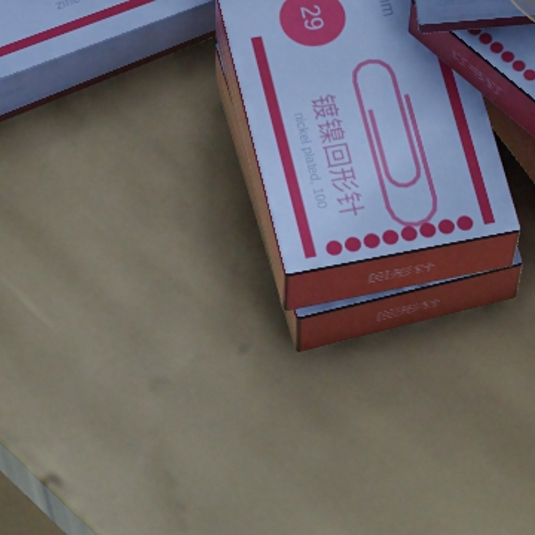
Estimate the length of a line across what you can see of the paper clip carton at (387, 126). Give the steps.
Physical size ≈ 3.9 cm
Edges: (247, 161), (484, 103)
Apparent size = √((484 − 247)² + (161 − 103)²) = 244 px
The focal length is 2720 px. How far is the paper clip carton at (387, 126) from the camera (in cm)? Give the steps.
Depth = focal length × physical size ÷ apparent size = 2720 × 3.9 ÷ 244 = 43.5 cm
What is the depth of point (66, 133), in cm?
46.2
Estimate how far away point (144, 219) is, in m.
0.456
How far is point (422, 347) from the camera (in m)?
0.448
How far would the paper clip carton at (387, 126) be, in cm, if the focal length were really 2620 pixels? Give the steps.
Depth = focal length × physical size ÷ apparent size = 2620 × 3.9 ÷ 244 = 41.9 cm
